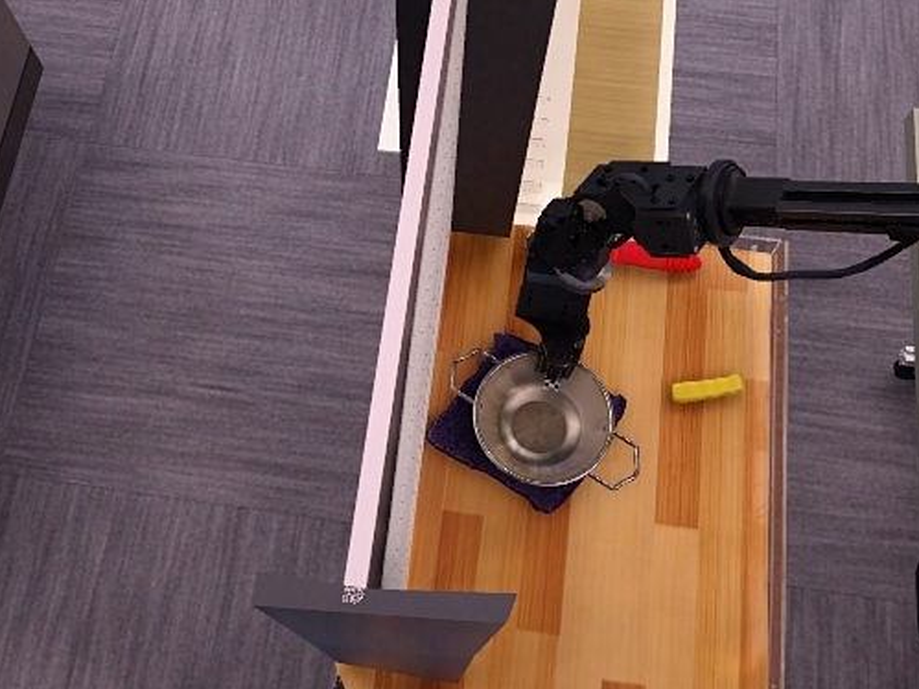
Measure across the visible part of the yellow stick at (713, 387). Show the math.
Real span ≈ 5.3 cm
Endpoints: (670, 394), (742, 383)
Span in pixels = √((742 − 670)² + (394 − 383)²) = 73 px
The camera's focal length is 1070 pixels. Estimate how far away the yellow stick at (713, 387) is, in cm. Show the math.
Depth = focal length × real span / span in pixels = 1070 × 5.3 / 73 = 77.7 cm
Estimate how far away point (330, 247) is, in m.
1.51
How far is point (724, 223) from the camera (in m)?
0.59
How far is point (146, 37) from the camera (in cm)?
165.1
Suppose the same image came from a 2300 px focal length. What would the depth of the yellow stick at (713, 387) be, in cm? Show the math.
Depth = focal length × real span / span in pixels = 2300 × 5.3 / 73 = 167.0 cm
